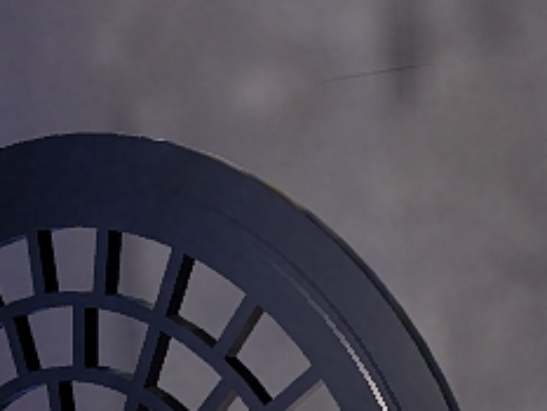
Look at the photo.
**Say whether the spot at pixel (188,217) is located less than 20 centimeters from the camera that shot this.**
Yes

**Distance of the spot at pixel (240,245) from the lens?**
12.8 centimeters, roughly.

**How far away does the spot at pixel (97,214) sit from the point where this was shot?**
About 13.7 centimeters.

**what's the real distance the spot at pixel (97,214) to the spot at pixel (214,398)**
Straight line: 2.5 centimeters.

